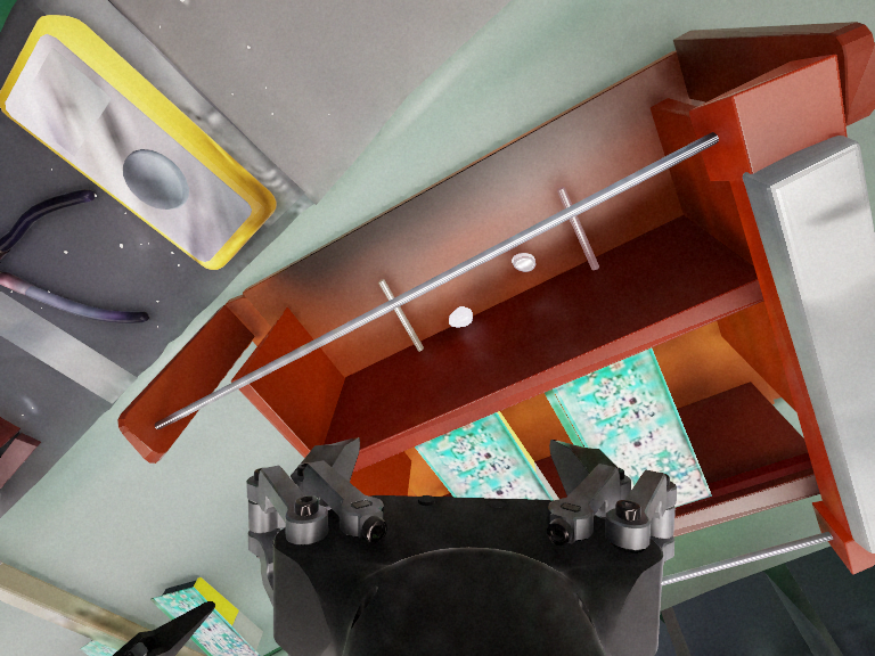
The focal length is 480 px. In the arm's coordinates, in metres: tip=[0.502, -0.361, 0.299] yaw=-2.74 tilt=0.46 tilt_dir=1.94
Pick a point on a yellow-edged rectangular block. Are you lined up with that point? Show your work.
Yellow-edged rectangular block: at (46, 99)
Where the gripper would land: (453, 268)
Gap right in the image ≈ -0.271 m
Gap up in the image ≈ 0.132 m
Image right, in the arm's axes = (cos(yaw), sin(yaw)) = (cos(-2.74), sin(-2.74)) = (-0.920, -0.391)
Image up, in the arm's axes = (-sin(yaw), cos(yaw)) = (0.391, -0.920)
Move = gap right × image right + gap up × image up = -0.271 × (-0.920, -0.391) + 0.132 × (0.391, -0.920) = (0.301, -0.015) m
New position = tip + move = (0.502, -0.361) + (0.301, -0.015) = (0.803, -0.376) m
Length of the move = √(0.301² + (-0.015)²) = 0.301 m
Lined up (within 0.02 m)? 0.301 ≥ 0.02, so no
